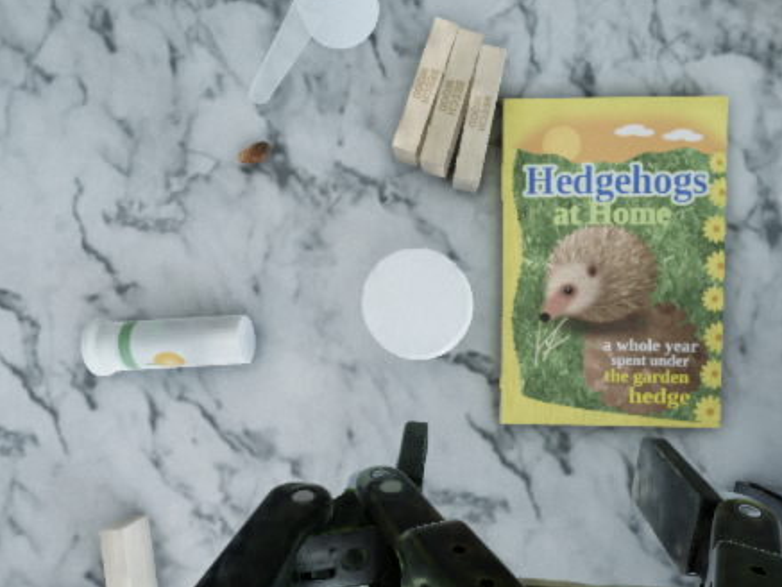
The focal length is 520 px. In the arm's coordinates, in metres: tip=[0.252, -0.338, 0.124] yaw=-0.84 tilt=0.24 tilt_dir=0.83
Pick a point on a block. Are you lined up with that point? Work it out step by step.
Block: pixel (487, 52)
Spot straight below the gripper: (489, 395)
Offset right in the picture ~ -0.016 m
Offset up in the picture ~ 0.193 m
Picture right, in the arm's axes = (cos(yaw), sin(yaw)) = (cos(-0.84), sin(-0.84)) = (0.667, -0.745)
Picture up, in the arm's axes = (-sin(yaw), cos(yaw)) = (0.745, 0.667)
Move = offset right * picture right + offset up * picture up = -0.016 * (0.667, -0.745) + 0.193 * (0.745, 0.667) = (0.133, 0.141) m
Goal = tip + move = (0.252, -0.338) + (0.133, 0.141) = (0.385, -0.197) m
Length of the move = sqrt(0.133**2 + 0.141**2) = 0.194 m
Lined up (within 0.02 m)? 0.194 >= 0.02, so no
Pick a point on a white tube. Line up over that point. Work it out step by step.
White tube: pixel (136, 340)
Spot straight below the gripper: (489, 395)
Offset right in the picture ~ -0.204 m
Offset up in the picture ~ 0.021 m
Picture right, in the arm's axes = (cos(yaw), sin(yaw)) = (cos(-0.84), sin(-0.84)) = (0.667, -0.745)
Picture up, in the arm's axes = (-sin(yaw), cos(yaw)) = (0.745, 0.667)
Move = offset right * picture right + offset up * picture up = -0.204 * (0.667, -0.745) + 0.021 * (0.745, 0.667) = (-0.120, 0.166) m
Goal = tip + move = (0.252, -0.338) + (-0.120, 0.166) = (0.132, -0.172) m
Length of the move = sqrt((-0.120)**2 + 0.166**2) = 0.205 m
Lined up before moving (within 0.02 m)? 0.205 >= 0.02, so no
